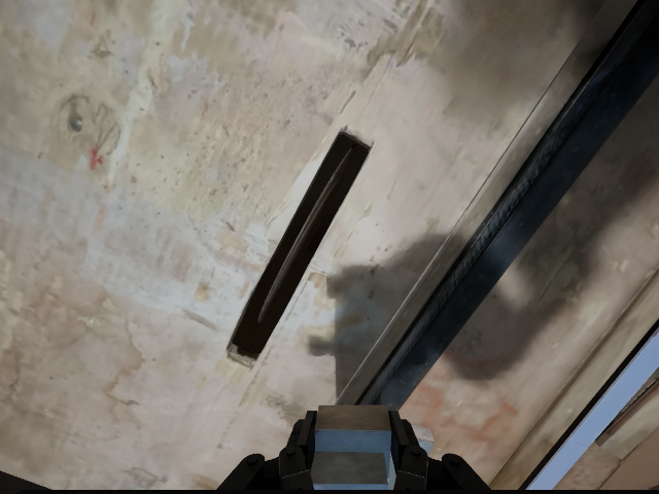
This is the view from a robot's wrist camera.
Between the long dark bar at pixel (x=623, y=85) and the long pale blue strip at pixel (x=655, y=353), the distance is three hundred thirty millimetres.
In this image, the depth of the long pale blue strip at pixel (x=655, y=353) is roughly two hundred fifty-six millimetres.
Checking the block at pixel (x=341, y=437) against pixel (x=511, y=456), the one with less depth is the block at pixel (x=341, y=437).
